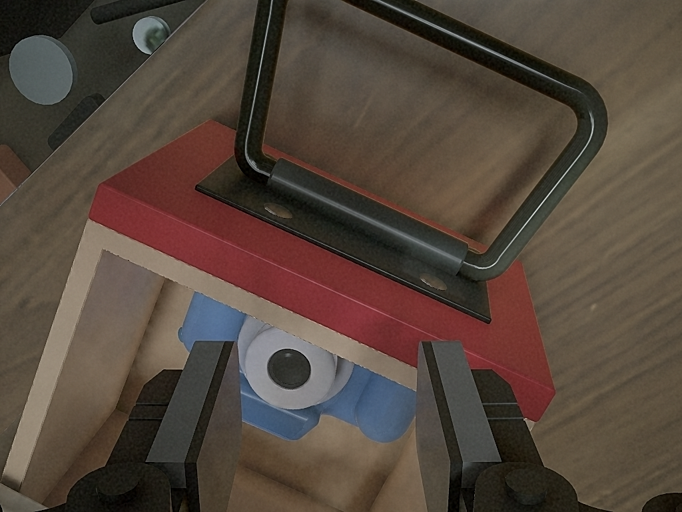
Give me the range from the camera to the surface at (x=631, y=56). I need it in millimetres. 239 mm
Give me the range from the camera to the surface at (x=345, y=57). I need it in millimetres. 253 mm
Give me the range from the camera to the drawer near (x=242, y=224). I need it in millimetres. 194 mm
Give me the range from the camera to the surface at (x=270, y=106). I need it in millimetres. 263 mm
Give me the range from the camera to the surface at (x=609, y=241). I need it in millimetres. 262 mm
